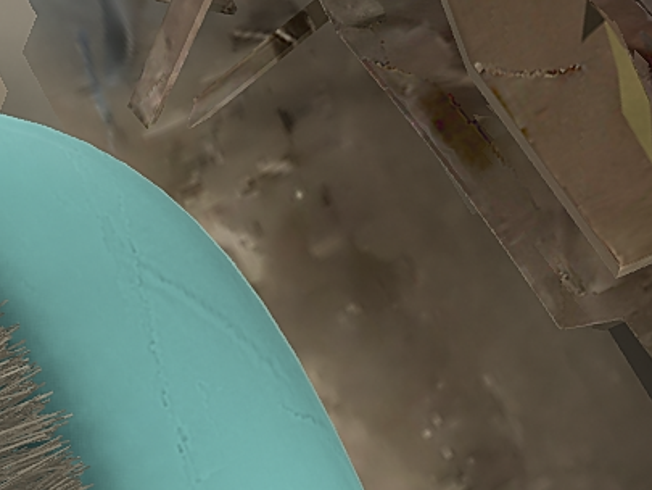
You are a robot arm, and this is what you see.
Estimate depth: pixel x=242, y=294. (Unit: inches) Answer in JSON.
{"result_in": 10.8}

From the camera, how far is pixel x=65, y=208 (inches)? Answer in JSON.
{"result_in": 10.4}

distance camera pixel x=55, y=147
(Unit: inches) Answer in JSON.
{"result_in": 10.7}

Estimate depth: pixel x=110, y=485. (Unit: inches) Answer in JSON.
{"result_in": 9.8}

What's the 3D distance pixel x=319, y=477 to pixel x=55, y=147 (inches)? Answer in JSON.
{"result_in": 4.0}

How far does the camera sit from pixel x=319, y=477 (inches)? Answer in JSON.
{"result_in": 10.3}

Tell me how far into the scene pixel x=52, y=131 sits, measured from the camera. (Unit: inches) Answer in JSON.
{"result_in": 11.0}

